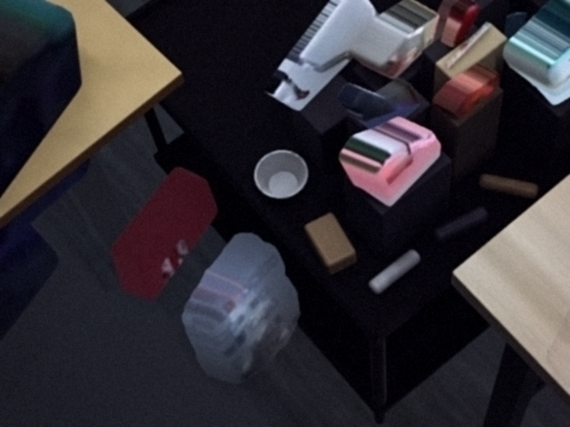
| the red-orange rounded block at [465, 88] range from camera (metres) | 1.57 |
| nearer to lens (the dark box at [372, 223] / pixel [315, 341]) | dark box at [372, 223] |
| the pink container at [393, 153] observed depth (metres) | 1.49 |
| pixel [437, 60] depth from viewpoint (metres) | 1.65 |
| measured depth of pixel [469, 296] (metres) | 1.39 |
| the red-orange rounded block at [465, 88] to the pink container at [393, 153] dist (metres) | 0.16 |
| deeper object, pixel [444, 359] vs pixel [456, 94] | pixel [444, 359] |
